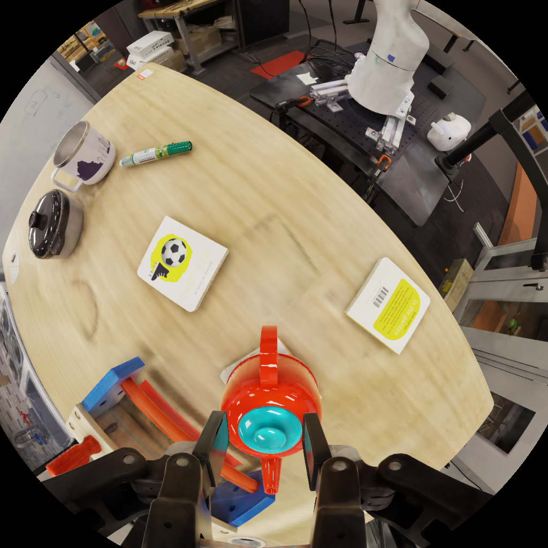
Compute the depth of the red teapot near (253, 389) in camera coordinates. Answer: 0.162 m
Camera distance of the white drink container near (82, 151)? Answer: 0.195 m
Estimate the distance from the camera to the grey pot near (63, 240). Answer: 0.219 m
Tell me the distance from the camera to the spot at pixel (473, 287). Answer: 0.970 m
